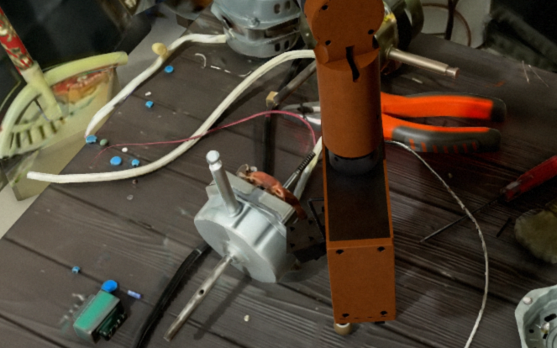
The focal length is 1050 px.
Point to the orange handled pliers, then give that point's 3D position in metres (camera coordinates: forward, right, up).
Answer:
(472, 106), at (0.987, 0.183, 0.064)

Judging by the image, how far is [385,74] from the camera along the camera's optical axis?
3.375ft

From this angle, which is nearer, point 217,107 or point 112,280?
point 112,280

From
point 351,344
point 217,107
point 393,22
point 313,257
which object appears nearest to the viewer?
point 313,257

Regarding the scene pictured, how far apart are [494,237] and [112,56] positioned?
79.8 cm

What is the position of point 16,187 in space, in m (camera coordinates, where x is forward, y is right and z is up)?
(1.520, -0.378, -0.019)

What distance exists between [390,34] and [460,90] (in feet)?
0.326

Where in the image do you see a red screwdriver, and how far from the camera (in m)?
(552, 164), 0.933 m

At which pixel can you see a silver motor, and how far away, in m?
(224, 218), 0.830 m

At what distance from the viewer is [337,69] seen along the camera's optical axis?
0.641 meters

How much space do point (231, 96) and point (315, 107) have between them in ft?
0.273

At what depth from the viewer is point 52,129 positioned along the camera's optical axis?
1.511 meters

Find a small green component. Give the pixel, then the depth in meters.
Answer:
[97, 308], 0.874 meters

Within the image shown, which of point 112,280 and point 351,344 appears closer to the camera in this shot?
point 351,344

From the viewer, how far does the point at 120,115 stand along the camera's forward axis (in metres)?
1.049

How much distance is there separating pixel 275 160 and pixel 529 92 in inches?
10.15

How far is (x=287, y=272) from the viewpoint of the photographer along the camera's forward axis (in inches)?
35.45

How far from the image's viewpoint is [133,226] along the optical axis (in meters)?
0.952

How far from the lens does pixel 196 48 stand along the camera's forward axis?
1.106 metres

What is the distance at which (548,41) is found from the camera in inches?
60.97

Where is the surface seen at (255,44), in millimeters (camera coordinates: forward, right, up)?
(1046, -23, 129)
